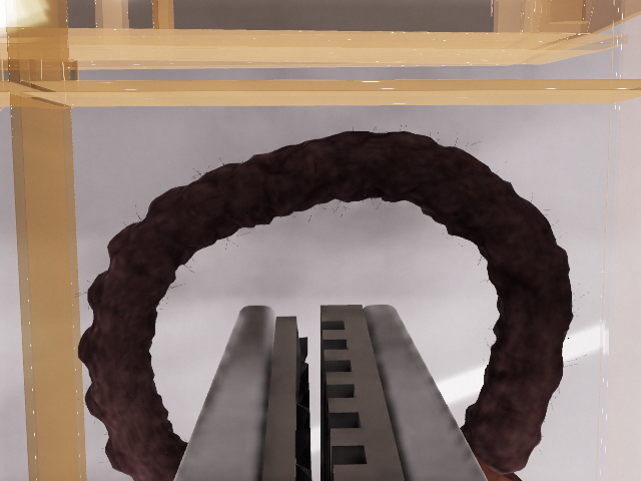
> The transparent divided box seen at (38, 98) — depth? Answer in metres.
0.078 m
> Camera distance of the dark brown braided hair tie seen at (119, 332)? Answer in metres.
0.084 m
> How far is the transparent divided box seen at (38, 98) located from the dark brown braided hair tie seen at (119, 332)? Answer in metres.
0.029 m
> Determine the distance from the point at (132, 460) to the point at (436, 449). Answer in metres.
0.055 m
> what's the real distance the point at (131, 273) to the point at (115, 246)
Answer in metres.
0.004 m
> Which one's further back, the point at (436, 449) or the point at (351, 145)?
the point at (351, 145)
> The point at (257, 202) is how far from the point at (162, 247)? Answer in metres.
0.013 m
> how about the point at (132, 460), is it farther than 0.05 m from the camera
yes
